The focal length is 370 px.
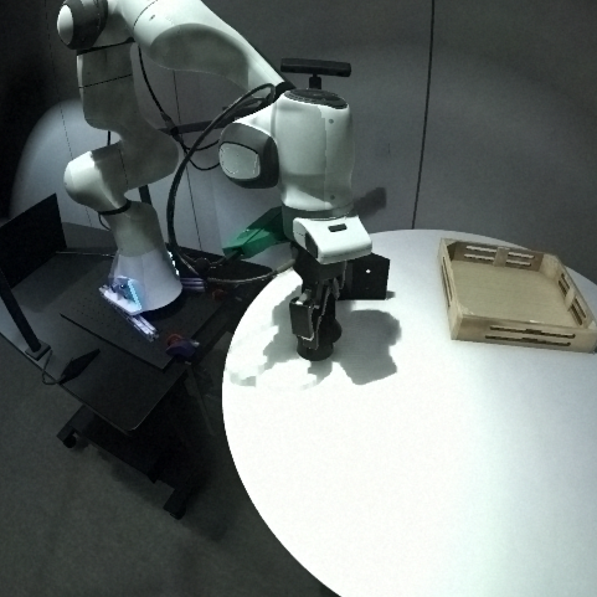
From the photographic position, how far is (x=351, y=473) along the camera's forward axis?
422 millimetres

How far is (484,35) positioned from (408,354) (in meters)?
1.000

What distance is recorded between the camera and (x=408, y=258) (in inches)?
32.04

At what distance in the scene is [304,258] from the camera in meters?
0.463

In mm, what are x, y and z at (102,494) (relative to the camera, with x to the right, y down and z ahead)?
(-911, 882, 1378)

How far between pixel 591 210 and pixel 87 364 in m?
1.507

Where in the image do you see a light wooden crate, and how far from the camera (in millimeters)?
(531, 289), 707 millimeters

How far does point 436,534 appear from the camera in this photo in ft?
1.137

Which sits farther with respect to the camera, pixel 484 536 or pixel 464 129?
pixel 464 129

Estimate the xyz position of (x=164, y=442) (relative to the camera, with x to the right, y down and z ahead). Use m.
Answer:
(-0.562, 0.591, 1.399)

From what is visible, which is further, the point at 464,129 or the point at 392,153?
the point at 392,153

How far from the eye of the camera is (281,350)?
1.971ft

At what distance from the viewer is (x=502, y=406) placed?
1.583ft

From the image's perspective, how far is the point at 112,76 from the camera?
539 mm

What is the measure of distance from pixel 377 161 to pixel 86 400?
1200 mm

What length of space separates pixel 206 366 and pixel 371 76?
5.395 ft

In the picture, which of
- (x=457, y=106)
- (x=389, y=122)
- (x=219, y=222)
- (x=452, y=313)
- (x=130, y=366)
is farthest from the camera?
(x=219, y=222)

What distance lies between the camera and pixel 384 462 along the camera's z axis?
1.416ft
